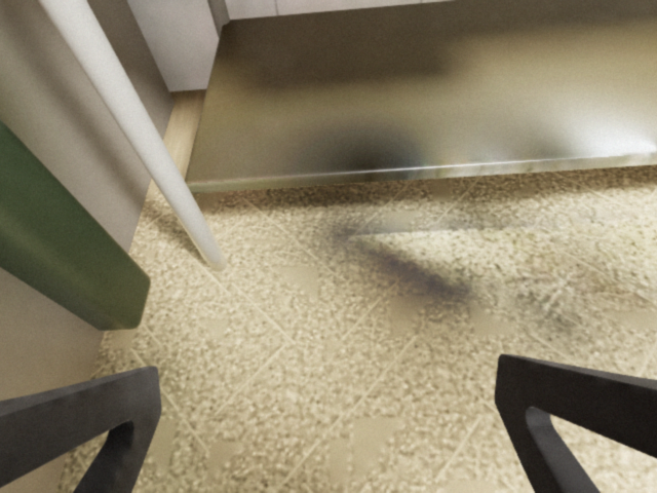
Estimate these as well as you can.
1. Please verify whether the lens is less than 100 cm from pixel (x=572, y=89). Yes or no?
Yes
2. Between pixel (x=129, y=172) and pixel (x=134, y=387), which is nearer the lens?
Pixel (x=134, y=387)
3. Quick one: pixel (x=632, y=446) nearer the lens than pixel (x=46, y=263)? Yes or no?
Yes
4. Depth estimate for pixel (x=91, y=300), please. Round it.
Approximately 60 cm
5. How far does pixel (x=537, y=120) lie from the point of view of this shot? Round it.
Approximately 66 cm
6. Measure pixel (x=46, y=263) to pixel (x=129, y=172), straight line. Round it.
Approximately 39 cm
